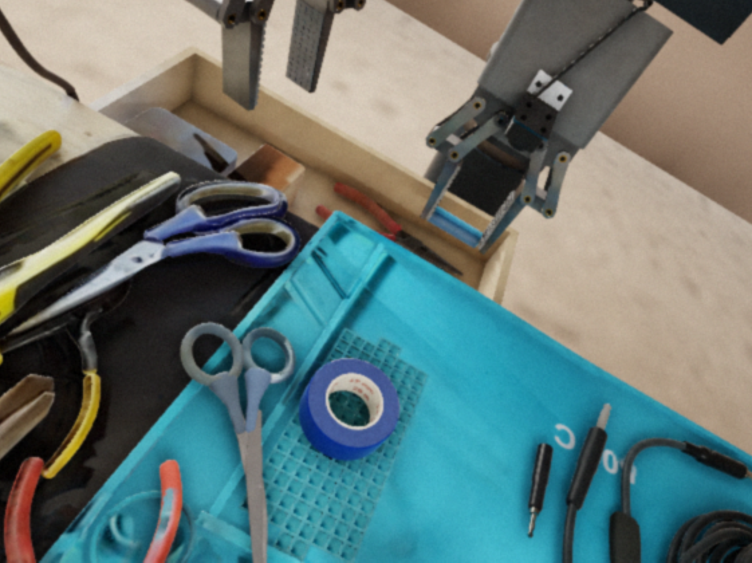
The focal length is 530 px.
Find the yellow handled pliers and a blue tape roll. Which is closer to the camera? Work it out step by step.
Yellow handled pliers: pixel (86, 315), depth: about 27.2 cm
Blue tape roll: pixel (347, 371), depth: about 30.4 cm
Comparison: 27.2 < 30.4
Closer to the camera: yellow handled pliers
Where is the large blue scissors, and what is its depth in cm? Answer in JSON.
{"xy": [98, 283], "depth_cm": 28.2}
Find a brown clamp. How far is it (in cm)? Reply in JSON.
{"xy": [8, 416], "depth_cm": 22.7}
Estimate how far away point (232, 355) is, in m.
0.302
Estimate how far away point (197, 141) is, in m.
0.457
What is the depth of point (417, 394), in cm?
34.0
